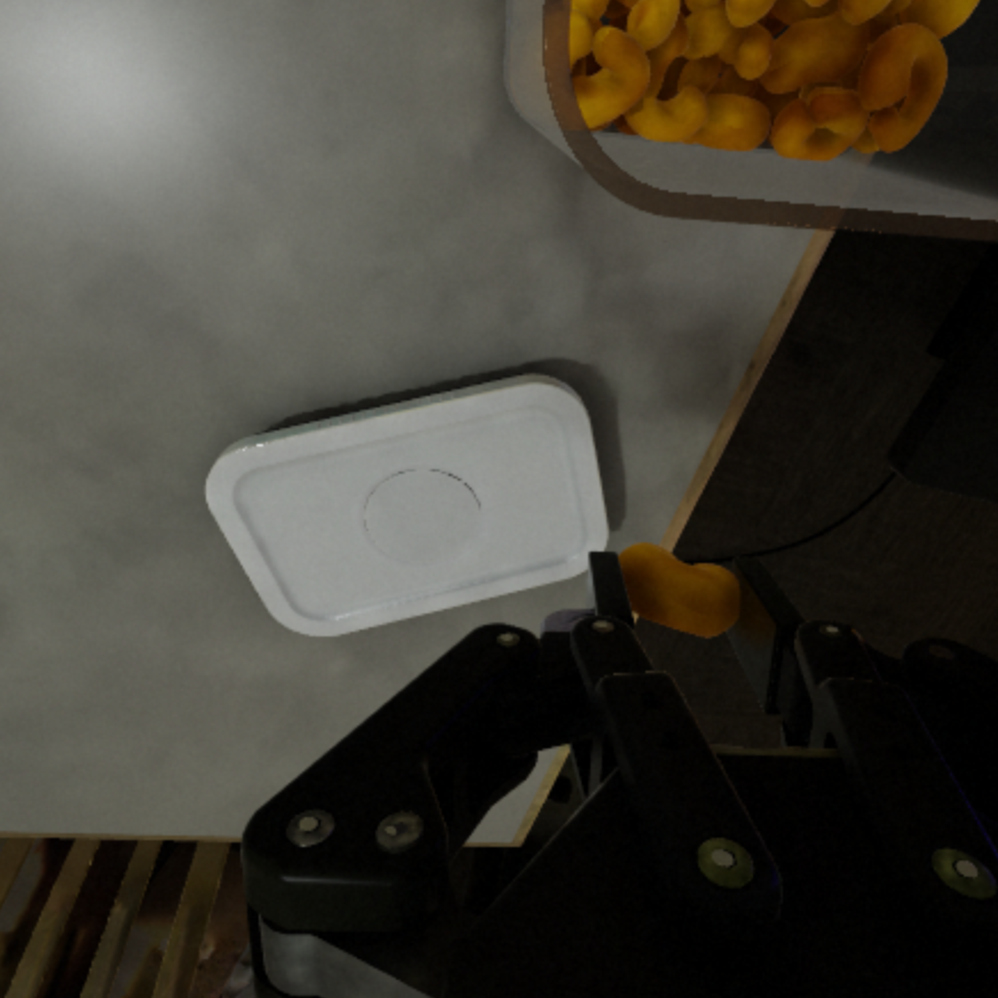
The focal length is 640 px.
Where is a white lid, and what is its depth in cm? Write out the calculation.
Location: (330, 564)
Edge pixels: (233, 549), (596, 461)
Apparent size = sqrt((596 - 233)^2 + (549 - 461)^2) = 374 px
True size ≈ 15.9 cm
Distance from the camera = focal length * true size / apparent size = 640 * 15.9 / 374 = 27.2 cm
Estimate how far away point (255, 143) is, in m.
0.226
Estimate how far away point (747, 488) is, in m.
1.306
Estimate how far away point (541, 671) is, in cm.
11.7
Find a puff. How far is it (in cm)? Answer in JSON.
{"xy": [646, 575], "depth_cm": 15.7}
